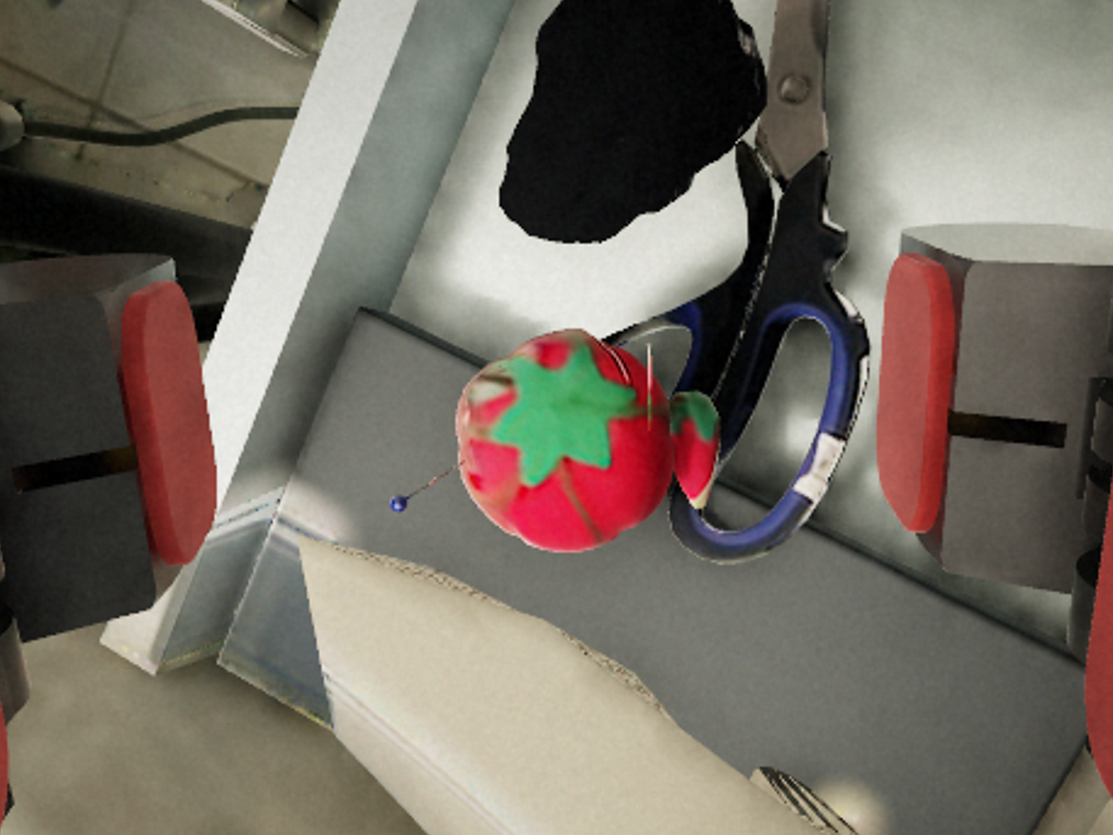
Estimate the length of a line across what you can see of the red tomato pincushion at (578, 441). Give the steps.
Physical size ~ 5.8 cm
Endpoints: (457, 410), (713, 477)
Apparent size = sqrt((713 - 457)**2 + (477 - 410)**2) = 265 px
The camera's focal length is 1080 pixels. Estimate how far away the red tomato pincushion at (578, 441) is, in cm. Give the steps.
Depth = focal length * physical size / apparent size = 1080 * 5.8 / 265 = 23.6 cm
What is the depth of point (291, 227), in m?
0.262
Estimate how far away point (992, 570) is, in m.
0.131
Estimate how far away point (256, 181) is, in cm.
96.1
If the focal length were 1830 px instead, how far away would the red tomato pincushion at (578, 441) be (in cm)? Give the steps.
Depth = focal length * physical size / apparent size = 1830 * 5.8 / 265 = 40.1 cm
